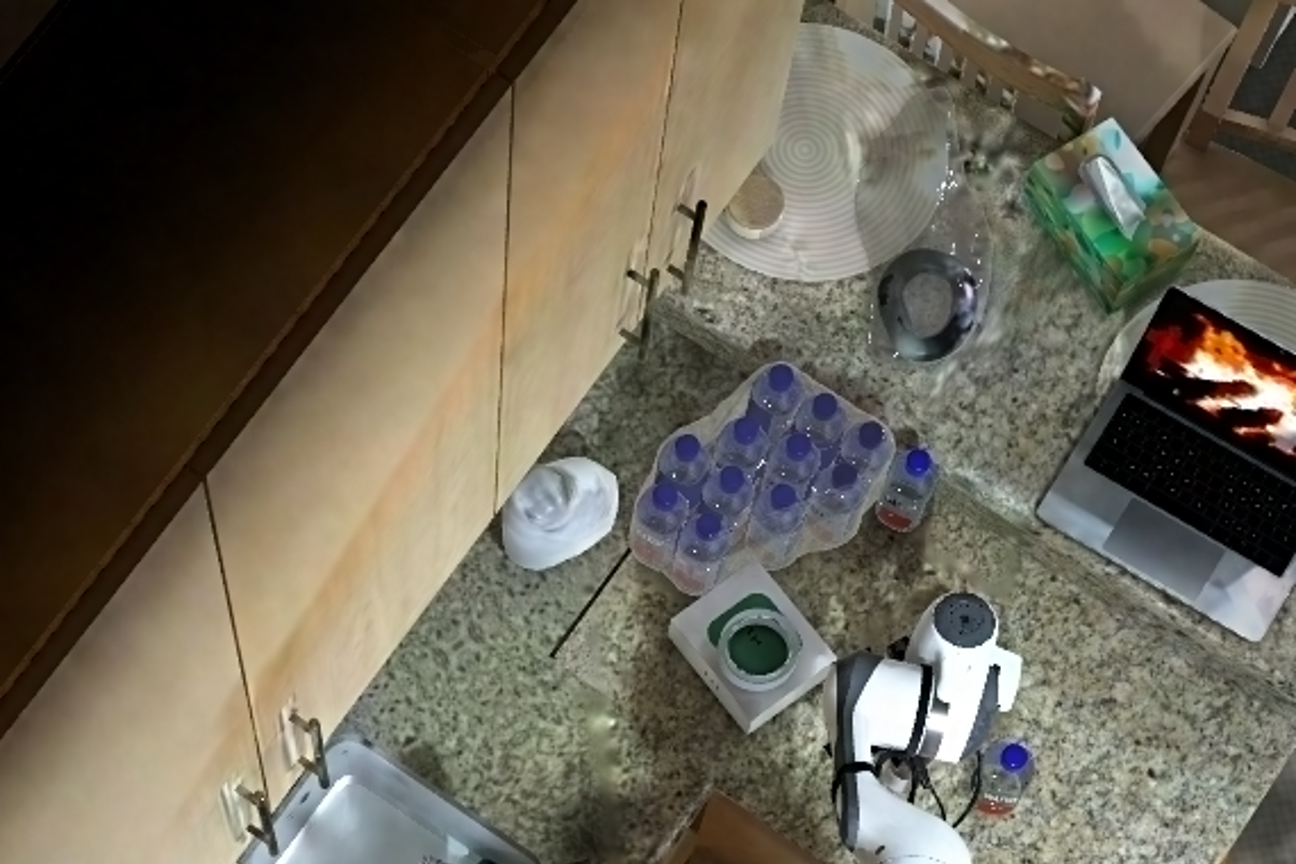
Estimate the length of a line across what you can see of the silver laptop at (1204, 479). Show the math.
Real span ≈ 33.5 cm
Edge pixels: (1145, 581), (1283, 345)
Apparent span = sqrt((1283 - 1145)^2 + (581 - 345)^2) = 273 px
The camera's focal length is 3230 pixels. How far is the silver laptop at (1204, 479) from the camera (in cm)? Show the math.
Depth = focal length * real span / apparent span = 3230 * 33.5 / 273 = 396.4 cm
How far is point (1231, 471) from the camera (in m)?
4.012
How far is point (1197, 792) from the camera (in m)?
4.012
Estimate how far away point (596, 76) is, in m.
2.789
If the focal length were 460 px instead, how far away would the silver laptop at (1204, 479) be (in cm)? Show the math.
Depth = focal length * real span / apparent span = 460 * 33.5 / 273 = 56.4 cm
